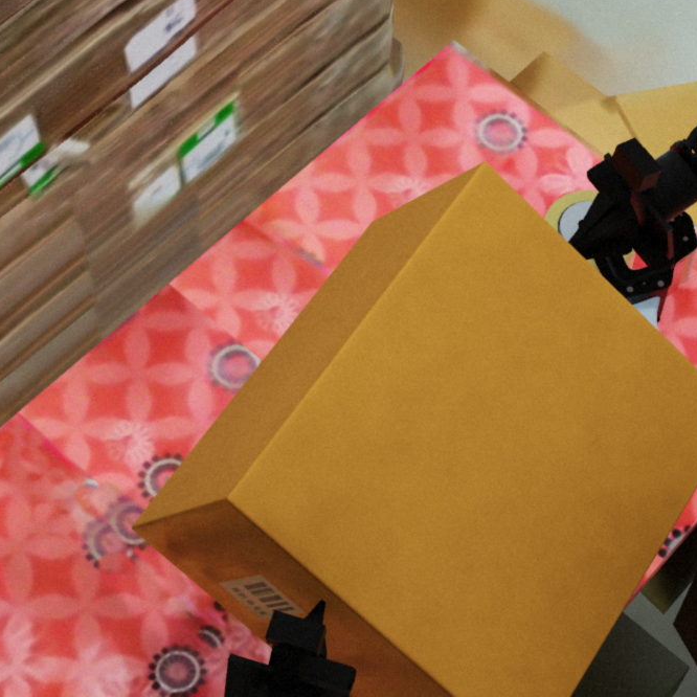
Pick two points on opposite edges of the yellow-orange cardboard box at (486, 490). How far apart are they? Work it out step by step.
Real size: about 41.0 cm
Edge pixels: (285, 331), (627, 602)
Apparent size = sqrt((627 - 285)^2 + (602 - 331)^2) = 436 px
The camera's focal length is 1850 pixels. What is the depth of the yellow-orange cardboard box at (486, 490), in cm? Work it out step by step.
Distance = focal length * real size / apparent size = 1850 * 41.0 / 436 = 174.0 cm
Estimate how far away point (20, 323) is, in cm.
205.9
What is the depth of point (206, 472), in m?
1.638
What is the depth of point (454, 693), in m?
1.582
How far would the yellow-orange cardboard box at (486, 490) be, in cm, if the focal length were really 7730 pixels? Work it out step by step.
Distance = focal length * real size / apparent size = 7730 * 41.0 / 436 = 726.9 cm
